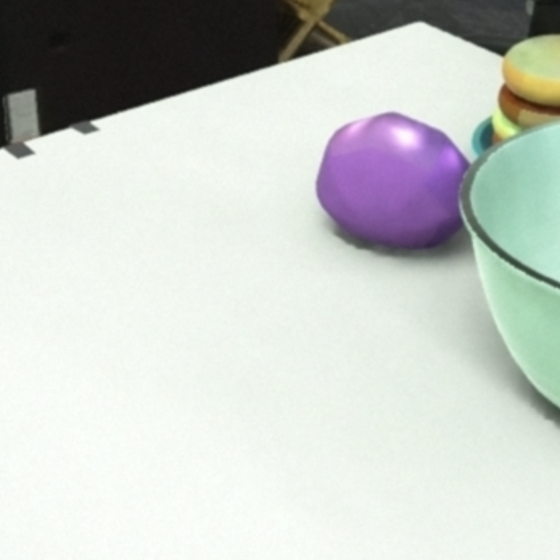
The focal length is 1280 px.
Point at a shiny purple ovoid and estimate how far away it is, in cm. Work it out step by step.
Position in the image: (366, 169)
Opposite edges: (376, 242), (416, 120)
Apparent size = √((416 - 376)² + (242 - 120)²) = 128 px
Physical size ≈ 6.4 cm
Distance from the camera = focal length × physical size / apparent size = 1280 × 6.4 / 128 = 64.0 cm
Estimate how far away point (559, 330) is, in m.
0.463
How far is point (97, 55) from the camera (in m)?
2.370
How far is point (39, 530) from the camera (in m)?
0.470
